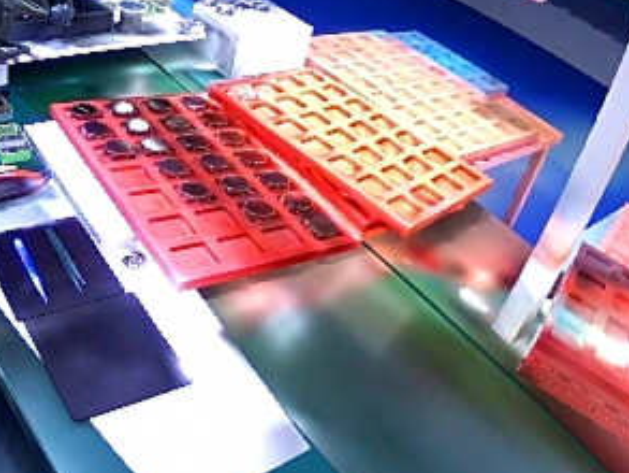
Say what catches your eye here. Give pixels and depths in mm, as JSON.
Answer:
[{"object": "white box", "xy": [288, 41], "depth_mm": 1521}, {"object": "empty tray", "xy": [305, 112], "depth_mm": 1314}, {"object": "red tray", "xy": [192, 248], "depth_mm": 965}]

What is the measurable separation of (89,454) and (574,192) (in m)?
0.68

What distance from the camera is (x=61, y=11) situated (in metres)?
1.11

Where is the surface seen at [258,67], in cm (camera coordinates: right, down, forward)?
(-11.9, -37.4, 150.9)

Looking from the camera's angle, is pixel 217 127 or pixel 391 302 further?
pixel 217 127

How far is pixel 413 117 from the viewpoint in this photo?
1.49 m

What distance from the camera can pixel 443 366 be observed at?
94.7 cm

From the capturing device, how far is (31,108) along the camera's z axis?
1.19m

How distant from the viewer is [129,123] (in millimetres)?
1165

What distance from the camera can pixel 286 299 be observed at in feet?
3.18

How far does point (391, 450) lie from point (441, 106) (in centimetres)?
96.9

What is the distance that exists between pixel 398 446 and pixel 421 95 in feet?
3.15

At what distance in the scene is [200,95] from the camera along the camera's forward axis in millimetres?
1341

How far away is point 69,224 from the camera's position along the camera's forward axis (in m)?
0.96

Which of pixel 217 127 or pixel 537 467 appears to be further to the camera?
pixel 217 127

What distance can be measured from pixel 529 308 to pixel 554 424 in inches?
6.72

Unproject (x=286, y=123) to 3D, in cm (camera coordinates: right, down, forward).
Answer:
(-5.0, -21.0, 128.4)

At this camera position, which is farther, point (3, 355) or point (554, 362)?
point (554, 362)
